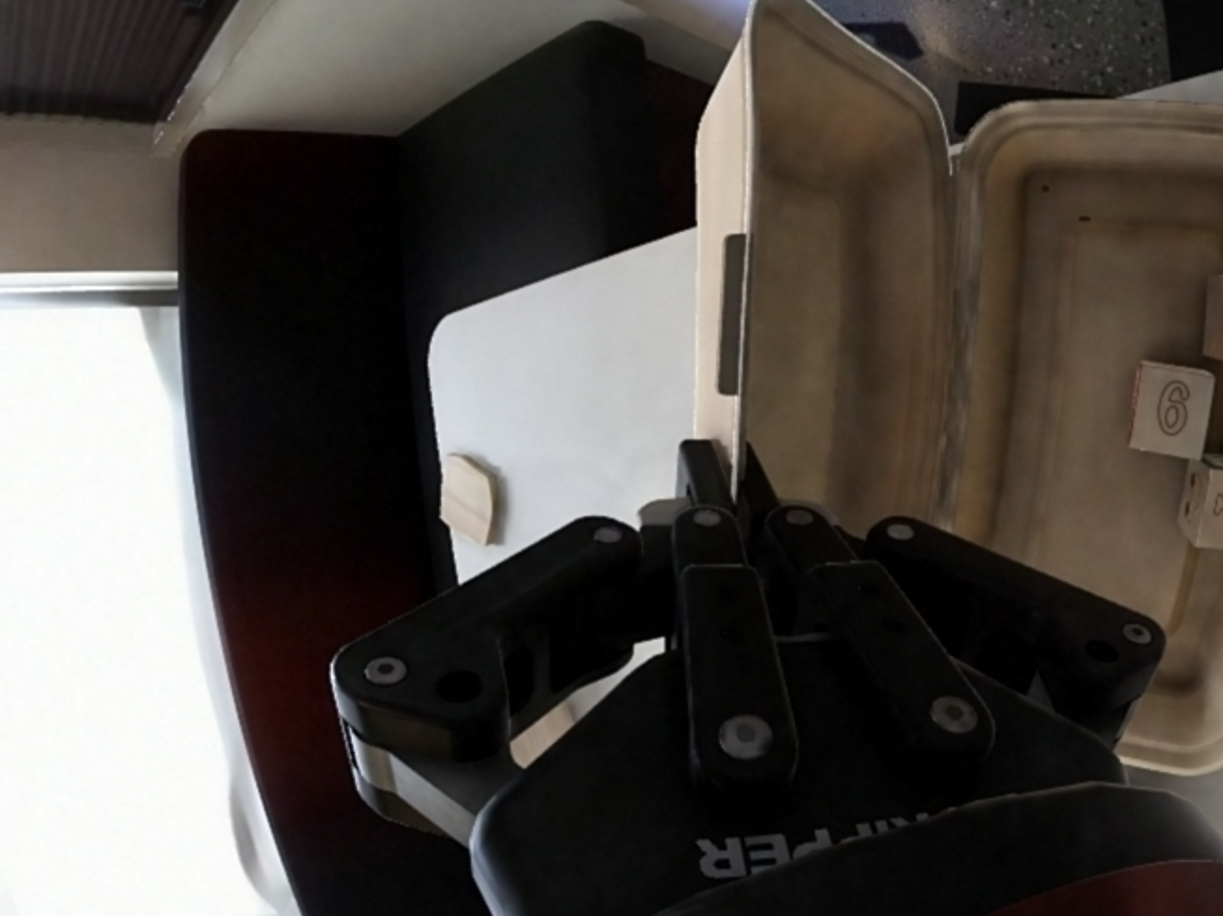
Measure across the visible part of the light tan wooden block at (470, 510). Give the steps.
Actual span ≈ 6.8 cm
Edges: (470, 456), (470, 540)
Span in the image = 540 - 456 = 84 px
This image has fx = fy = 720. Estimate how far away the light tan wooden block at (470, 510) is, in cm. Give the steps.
Distance from the camera = focal length * actual span / span in the image = 720 * 6.8 / 84 = 58.3 cm
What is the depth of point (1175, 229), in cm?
21.2
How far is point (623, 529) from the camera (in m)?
0.121
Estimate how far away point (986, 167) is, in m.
0.235
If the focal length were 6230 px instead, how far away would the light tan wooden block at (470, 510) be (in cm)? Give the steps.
Distance from the camera = focal length * actual span / span in the image = 6230 * 6.8 / 84 = 504.3 cm
